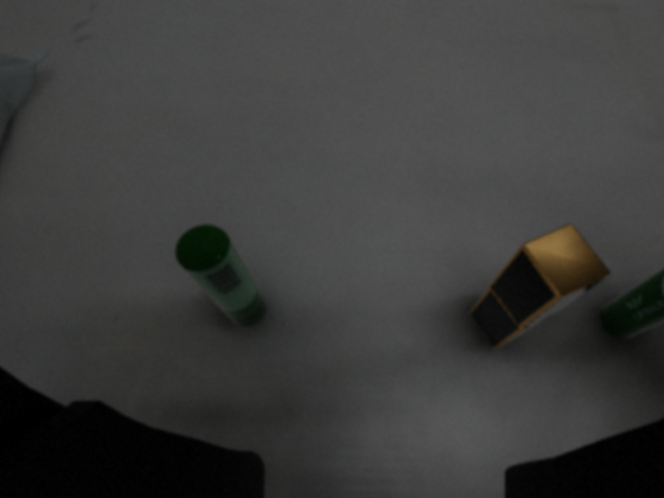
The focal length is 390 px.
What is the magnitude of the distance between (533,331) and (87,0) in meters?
0.411

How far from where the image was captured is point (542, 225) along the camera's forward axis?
220 mm

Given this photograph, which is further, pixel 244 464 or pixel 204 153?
pixel 204 153

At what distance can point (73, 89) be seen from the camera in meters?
0.289

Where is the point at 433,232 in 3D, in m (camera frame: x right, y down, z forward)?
(0.060, -0.009, 0.222)

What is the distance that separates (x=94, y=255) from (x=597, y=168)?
0.306 m

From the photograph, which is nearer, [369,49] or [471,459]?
[471,459]

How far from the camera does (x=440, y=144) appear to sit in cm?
25.2

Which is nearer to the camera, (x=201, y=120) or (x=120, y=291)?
(x=120, y=291)

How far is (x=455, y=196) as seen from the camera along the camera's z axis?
0.232 metres

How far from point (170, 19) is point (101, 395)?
28.1 cm

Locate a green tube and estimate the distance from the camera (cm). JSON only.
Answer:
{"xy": [618, 329], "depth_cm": 18.0}

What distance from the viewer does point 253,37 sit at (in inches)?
12.21

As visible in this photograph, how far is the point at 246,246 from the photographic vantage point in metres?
0.224

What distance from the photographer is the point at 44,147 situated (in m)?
0.265

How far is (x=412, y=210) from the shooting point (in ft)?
0.753

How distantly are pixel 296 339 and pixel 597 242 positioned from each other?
0.591 feet

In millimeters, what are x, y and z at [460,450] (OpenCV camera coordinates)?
(58, 91, 169)
